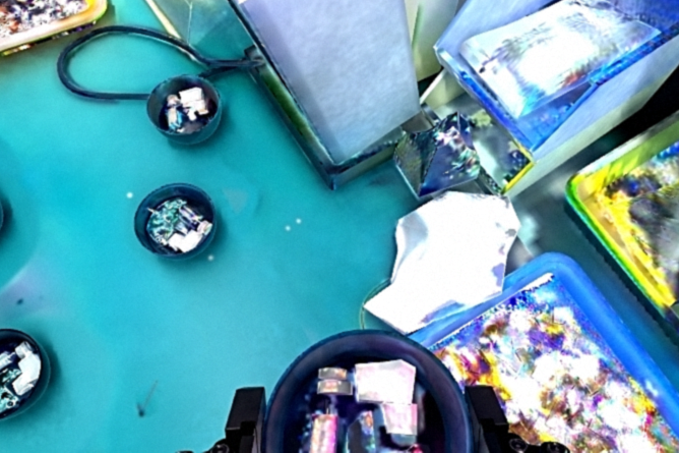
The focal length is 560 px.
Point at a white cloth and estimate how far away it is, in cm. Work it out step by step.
Location: (472, 250)
Endpoints: (418, 208), (460, 310)
Span in pixels = √((460 − 418)² + (310 − 208)²) = 110 px
Physical span ≈ 9.0 cm
Distance = focal length × physical span / span in pixels = 560 × 9.0 / 110 = 45.8 cm
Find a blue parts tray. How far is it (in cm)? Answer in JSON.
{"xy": [662, 391], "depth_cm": 40.7}
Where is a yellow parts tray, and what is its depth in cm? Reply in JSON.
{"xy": [5, 43], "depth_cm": 50.1}
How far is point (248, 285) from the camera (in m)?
0.45
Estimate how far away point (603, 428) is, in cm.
40.3
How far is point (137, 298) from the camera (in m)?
0.44
